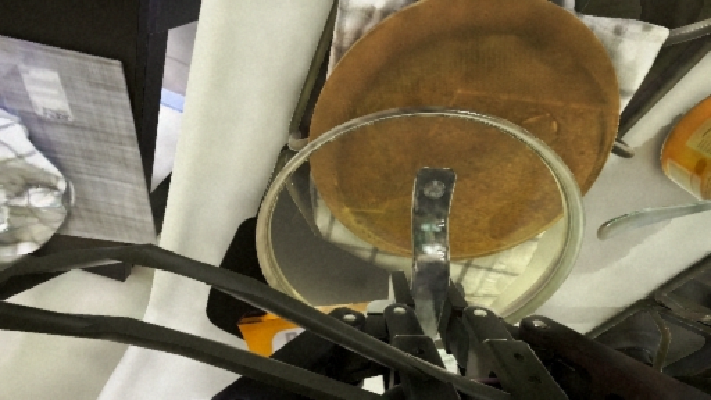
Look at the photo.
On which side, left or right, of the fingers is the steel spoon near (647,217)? Easy: right.
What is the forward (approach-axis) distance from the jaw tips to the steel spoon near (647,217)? The steel spoon near (647,217) is 2.4 centimetres ahead.
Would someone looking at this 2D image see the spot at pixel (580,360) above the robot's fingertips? No.
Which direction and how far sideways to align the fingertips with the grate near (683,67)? About 17.8 centimetres right, I think.
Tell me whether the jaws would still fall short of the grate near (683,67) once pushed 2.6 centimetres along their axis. yes
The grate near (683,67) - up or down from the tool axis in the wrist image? Head up to aim at the grate near (683,67).
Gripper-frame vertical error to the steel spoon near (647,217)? That's 3.3 centimetres up, gripper frame.
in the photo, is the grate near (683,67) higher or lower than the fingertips The grate near (683,67) is higher in the photo.
